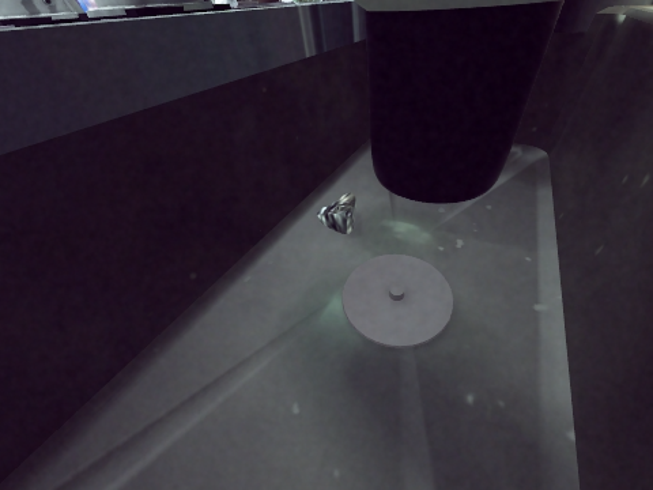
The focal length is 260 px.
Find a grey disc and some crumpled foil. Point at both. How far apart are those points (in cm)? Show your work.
Grey disc: pixel (385, 296), depth ≈ 25.7 cm
Crumpled foil: pixel (340, 208), depth ≈ 30.6 cm
Offset across the image ≈ 10.6 cm
Depth offset = 30.6 - 25.7 = 4.9 cm
Straight-line distance = √(offset across the image² + depth offset²) = √(10.6² + 4.9²) = 11.7 cm
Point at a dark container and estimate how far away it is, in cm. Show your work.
Pixel: (459, 82)
Opposite edges: (464, 8), (473, 198)
Apparent span = √((473 - 464)² + (198 - 8)²) = 190 px
Real span ≈ 20.0 cm
Depth = focal length × real span / apparent span = 260 × 20.0 / 190 = 27.4 cm
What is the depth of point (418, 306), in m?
0.247
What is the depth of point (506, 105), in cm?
27.8
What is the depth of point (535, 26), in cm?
23.5
